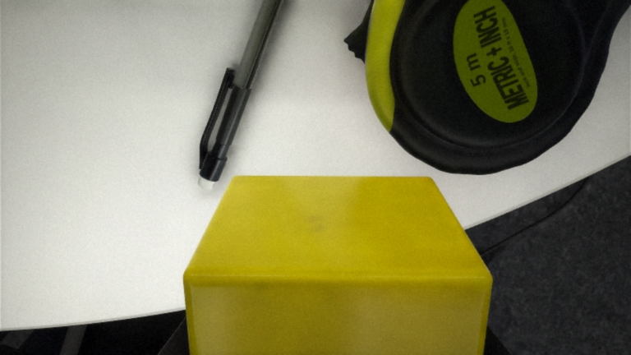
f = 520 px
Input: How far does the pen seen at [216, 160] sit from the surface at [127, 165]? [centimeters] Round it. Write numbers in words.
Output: four centimetres
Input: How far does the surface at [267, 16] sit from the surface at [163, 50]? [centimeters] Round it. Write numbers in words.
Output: four centimetres
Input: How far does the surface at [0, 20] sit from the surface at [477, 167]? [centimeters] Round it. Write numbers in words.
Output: eighteen centimetres
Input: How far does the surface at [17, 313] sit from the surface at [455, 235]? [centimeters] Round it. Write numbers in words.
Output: twenty-two centimetres
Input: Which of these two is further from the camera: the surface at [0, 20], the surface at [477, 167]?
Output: the surface at [0, 20]
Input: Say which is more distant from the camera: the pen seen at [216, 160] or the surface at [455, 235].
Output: the pen seen at [216, 160]
